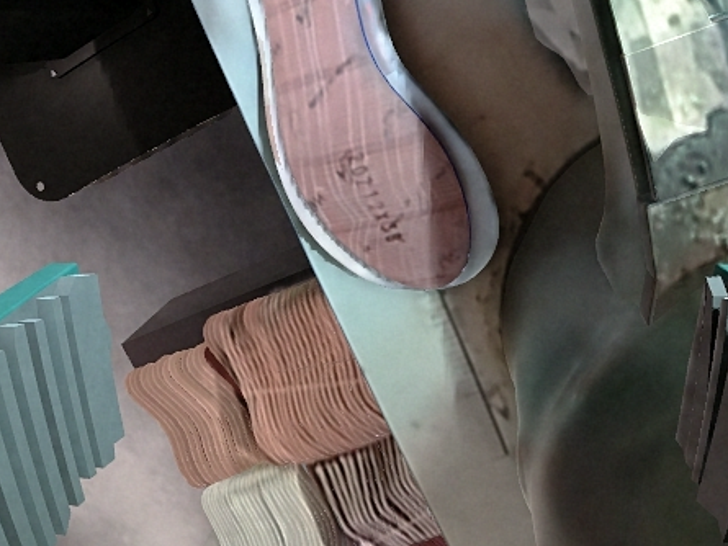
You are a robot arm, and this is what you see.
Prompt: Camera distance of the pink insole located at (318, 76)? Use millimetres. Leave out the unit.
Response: 325

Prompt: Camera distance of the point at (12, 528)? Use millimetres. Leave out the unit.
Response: 55

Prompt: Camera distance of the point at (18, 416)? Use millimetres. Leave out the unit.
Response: 58

